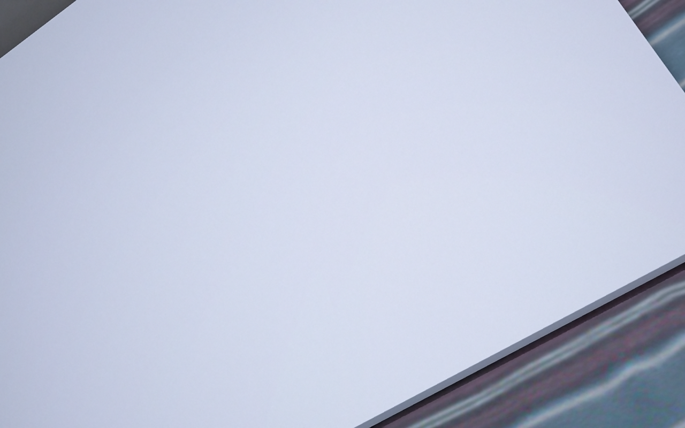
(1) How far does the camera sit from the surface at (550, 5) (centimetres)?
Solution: 47.8
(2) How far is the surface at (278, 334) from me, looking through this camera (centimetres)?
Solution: 48.3
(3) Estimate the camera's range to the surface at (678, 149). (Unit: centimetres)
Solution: 41.0
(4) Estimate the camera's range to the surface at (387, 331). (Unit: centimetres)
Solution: 44.9
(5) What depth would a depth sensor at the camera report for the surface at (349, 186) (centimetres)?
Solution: 49.8
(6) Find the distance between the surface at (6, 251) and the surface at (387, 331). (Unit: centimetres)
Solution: 32.1
